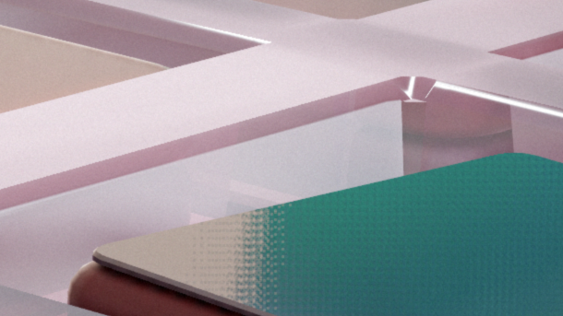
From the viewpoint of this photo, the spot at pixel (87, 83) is 40.7 cm away.
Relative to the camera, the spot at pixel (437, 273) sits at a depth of 34.9 cm.
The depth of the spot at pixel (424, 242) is 35.7 cm.
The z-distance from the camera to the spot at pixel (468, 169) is 37.9 cm.
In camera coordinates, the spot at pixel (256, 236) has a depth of 35.8 cm.
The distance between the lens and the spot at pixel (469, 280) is 34.8 cm.
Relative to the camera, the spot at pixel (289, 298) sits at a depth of 34.2 cm.
